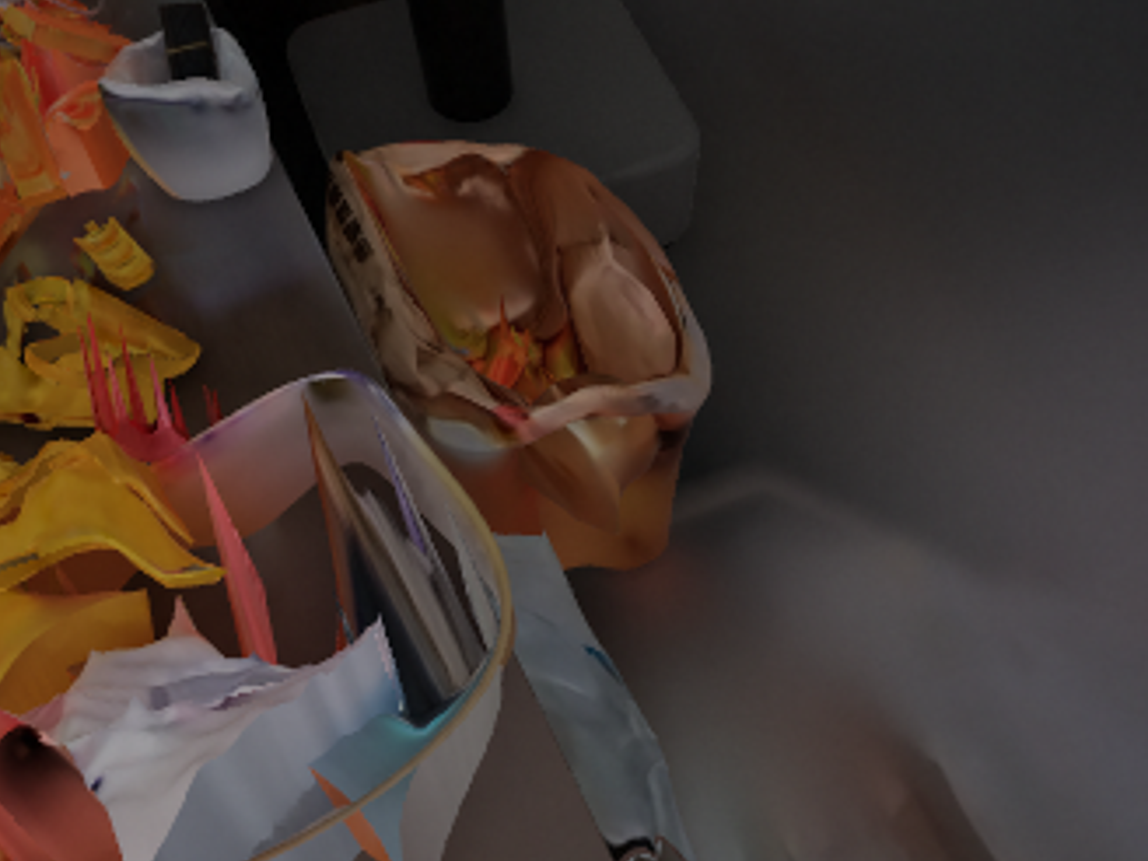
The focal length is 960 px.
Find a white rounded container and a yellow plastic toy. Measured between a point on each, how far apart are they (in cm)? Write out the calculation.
White rounded container: pixel (166, 131), depth ≈ 72.4 cm
Yellow plastic toy: pixel (169, 351), depth ≈ 71.7 cm
Gap across the image ≈ 16.8 cm
Depth gap = 72.4 − 71.7 = 0.7 cm
Straight-line distance = √(gap across the image² + depth gap²) = √(16.8² + 0.7²) = 16.8 cm
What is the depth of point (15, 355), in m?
0.701
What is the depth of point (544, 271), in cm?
118.6
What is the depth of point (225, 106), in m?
0.730
